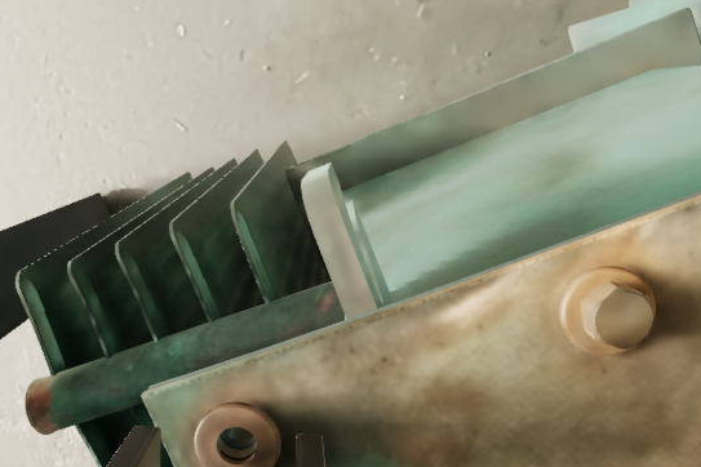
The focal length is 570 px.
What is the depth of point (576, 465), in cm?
15.6
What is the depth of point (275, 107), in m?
1.171
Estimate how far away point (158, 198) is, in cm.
85.2
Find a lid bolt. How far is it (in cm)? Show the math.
Location: (620, 310)
Edges: (607, 344), (627, 286)
Size in pixels = sqrt((627 - 607)^2 + (344 - 286)^2) = 61 px
True size ≈ 1.5 cm
Depth = focal length * true size / size in pixels = 570 * 1.5 / 61 = 14.0 cm
